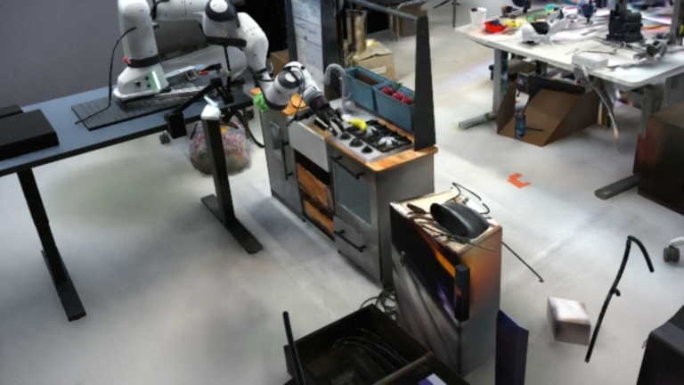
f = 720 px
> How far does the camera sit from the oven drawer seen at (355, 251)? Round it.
10 ft
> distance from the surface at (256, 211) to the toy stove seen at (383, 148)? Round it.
3 ft
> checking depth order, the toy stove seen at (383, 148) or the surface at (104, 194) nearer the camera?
the toy stove seen at (383, 148)
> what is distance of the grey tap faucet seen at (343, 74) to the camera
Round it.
10 ft
